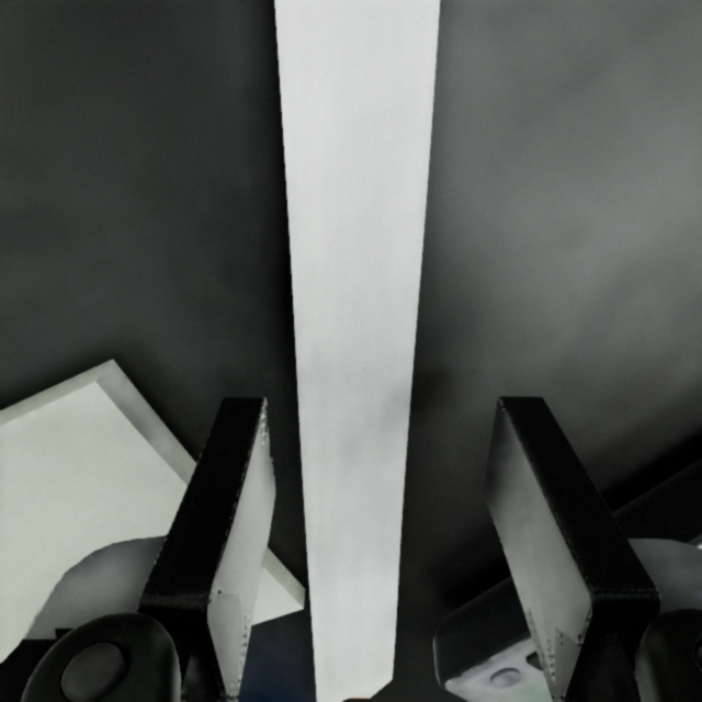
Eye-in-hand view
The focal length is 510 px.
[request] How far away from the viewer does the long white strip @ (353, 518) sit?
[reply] approx. 11.3 cm
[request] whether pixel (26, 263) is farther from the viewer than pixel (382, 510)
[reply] nope
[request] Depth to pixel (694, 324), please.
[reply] approx. 9.6 cm
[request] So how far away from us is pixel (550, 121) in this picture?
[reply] approx. 7.8 cm
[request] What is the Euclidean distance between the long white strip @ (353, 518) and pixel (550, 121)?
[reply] approx. 8.6 cm
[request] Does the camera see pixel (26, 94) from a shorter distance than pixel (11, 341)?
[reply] yep
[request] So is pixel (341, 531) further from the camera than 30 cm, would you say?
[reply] nope
